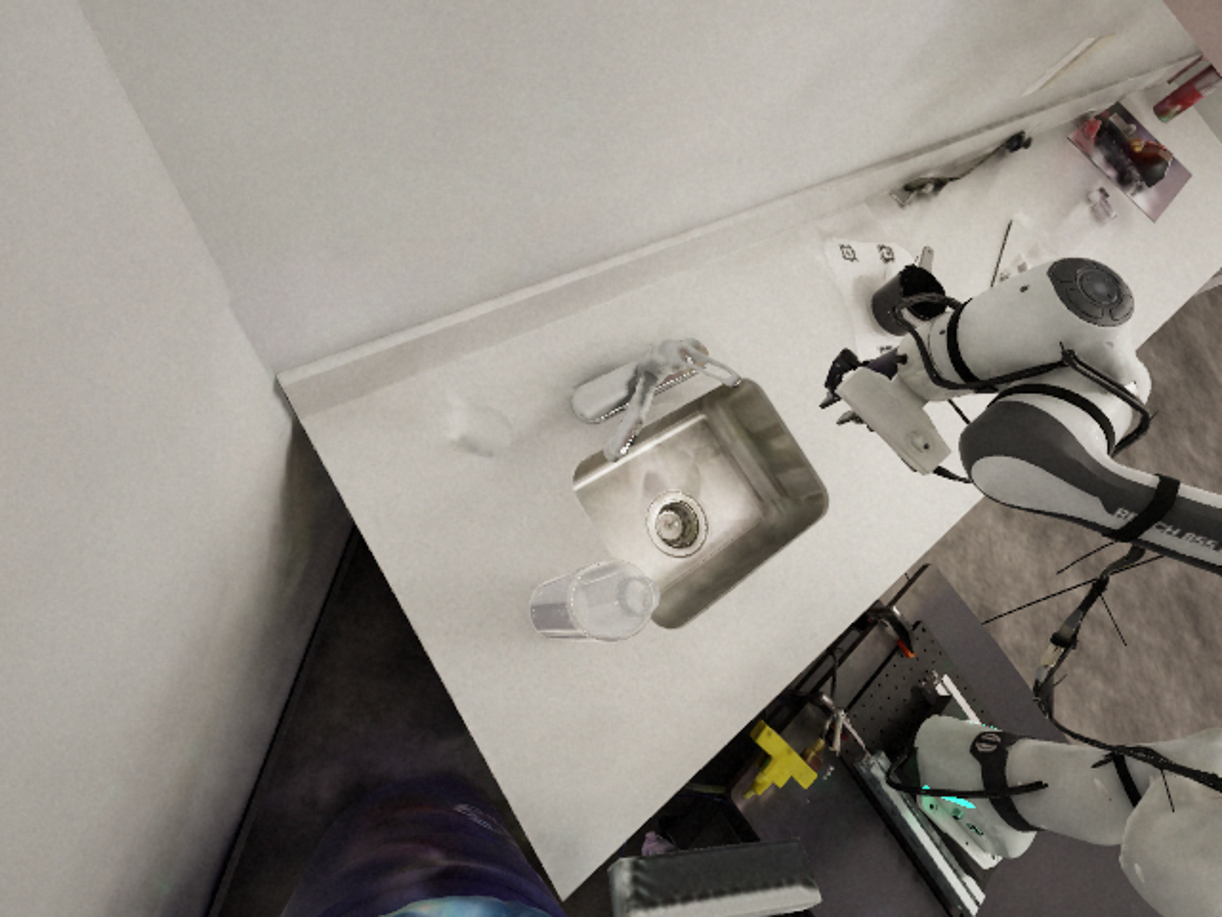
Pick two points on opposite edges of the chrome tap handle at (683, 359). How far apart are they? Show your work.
Actual size: about 11.6 cm
Opposite edges: (649, 353), (732, 368)
Apparent size = sqrt((732 - 649)^2 + (368 - 353)^2) = 84 px
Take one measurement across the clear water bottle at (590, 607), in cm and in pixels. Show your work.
Actual size: about 6.8 cm
Opposite edges: (590, 564), (590, 641)
Apparent size = 641 - 564 = 77 px
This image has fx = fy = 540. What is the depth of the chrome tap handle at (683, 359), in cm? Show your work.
Distance = focal length * actual size / apparent size = 540 * 11.6 / 84 = 74.6 cm
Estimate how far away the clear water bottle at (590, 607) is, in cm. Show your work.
Distance = focal length * actual size / apparent size = 540 * 6.8 / 77 = 47.7 cm
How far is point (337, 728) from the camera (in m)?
1.28
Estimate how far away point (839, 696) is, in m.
0.94
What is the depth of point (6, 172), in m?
0.22
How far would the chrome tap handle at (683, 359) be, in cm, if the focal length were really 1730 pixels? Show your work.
Distance = focal length * actual size / apparent size = 1730 * 11.6 / 84 = 238.9 cm
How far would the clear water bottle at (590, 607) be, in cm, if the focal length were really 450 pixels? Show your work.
Distance = focal length * actual size / apparent size = 450 * 6.8 / 77 = 39.7 cm
